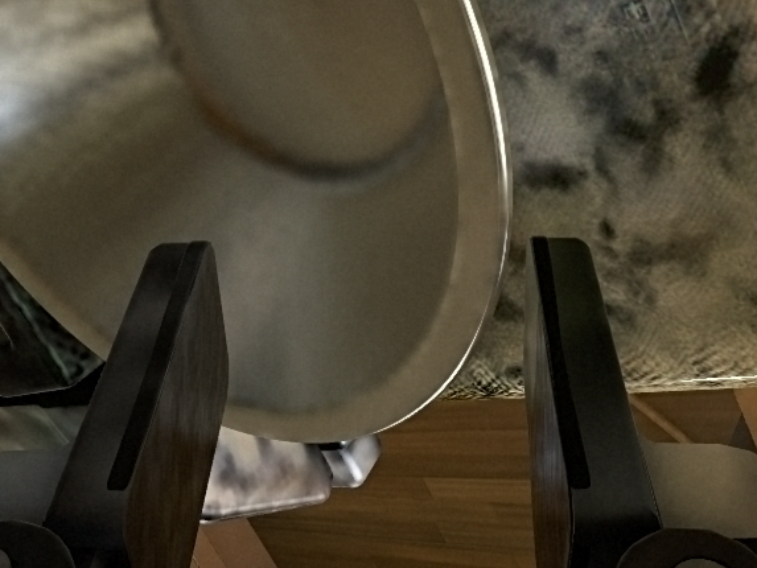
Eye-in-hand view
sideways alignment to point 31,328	10.8 centimetres left
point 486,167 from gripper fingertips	2.5 centimetres
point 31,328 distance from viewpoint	26.9 centimetres
